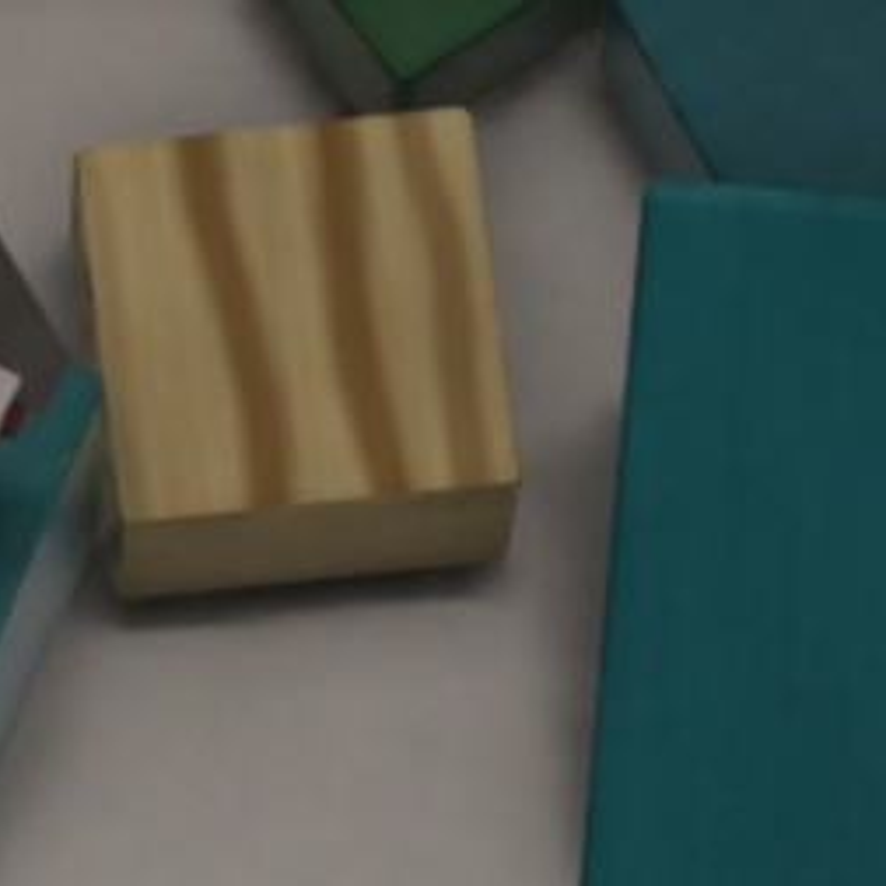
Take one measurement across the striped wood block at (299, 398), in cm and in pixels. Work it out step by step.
Real size ≈ 3.3 cm
Opposite edges: (271, 126), (319, 577)
Size in the image = √((319 − 271)² + (577 − 126)²) = 454 px
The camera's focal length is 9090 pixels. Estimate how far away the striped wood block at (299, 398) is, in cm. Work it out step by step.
Distance from the camera = focal length × real size / size in the image = 9090 × 3.3 / 454 = 66.1 cm
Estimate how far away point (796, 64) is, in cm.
66.2
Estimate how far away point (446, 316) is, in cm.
65.4
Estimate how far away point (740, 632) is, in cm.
64.5
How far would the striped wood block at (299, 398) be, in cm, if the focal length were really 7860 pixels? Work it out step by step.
Distance from the camera = focal length × real size / size in the image = 7860 × 3.3 / 454 = 57.1 cm
